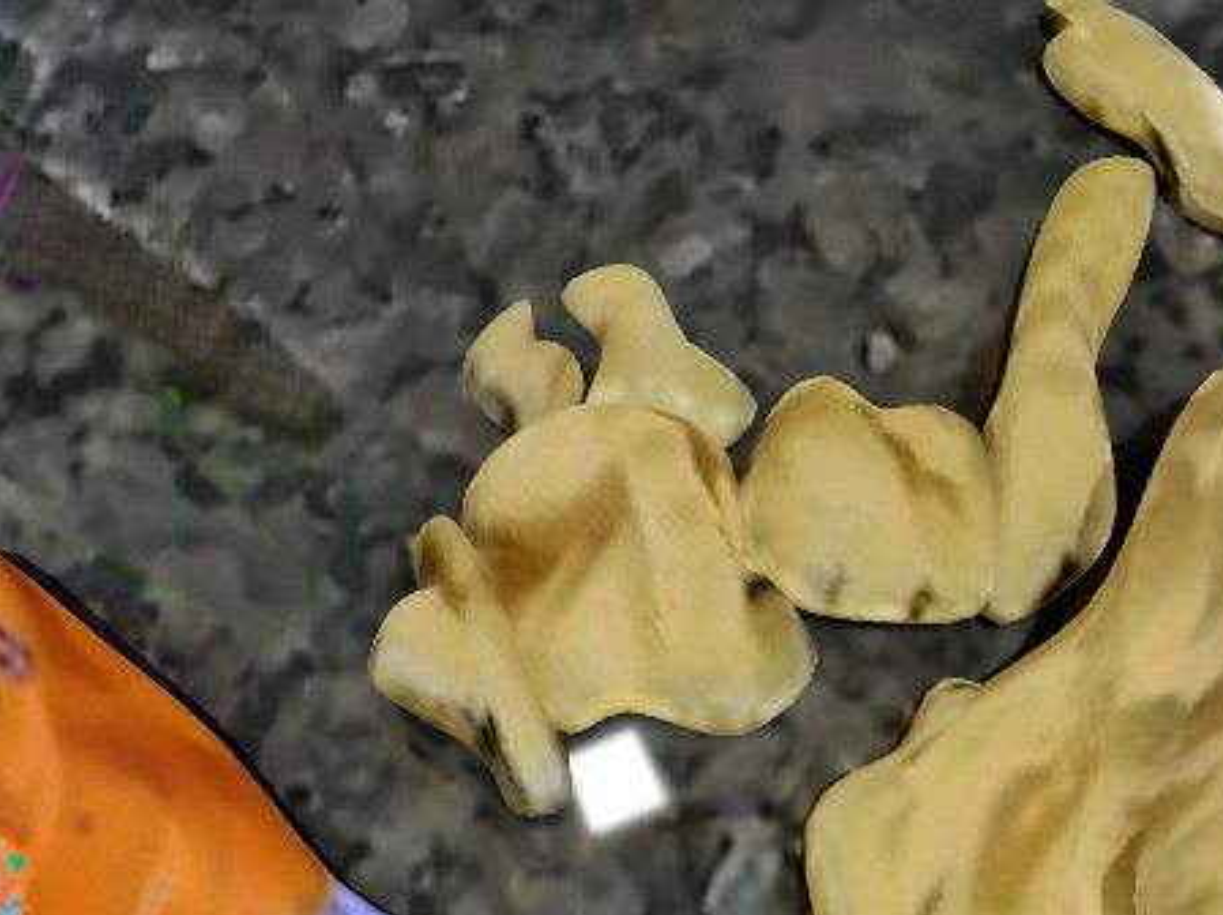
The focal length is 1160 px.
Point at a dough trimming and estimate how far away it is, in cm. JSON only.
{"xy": [1069, 456], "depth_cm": 14.6}
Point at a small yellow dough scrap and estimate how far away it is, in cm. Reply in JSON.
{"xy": [1137, 69], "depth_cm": 15.9}
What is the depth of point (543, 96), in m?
0.175
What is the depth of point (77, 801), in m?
0.142
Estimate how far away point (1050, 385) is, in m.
0.148
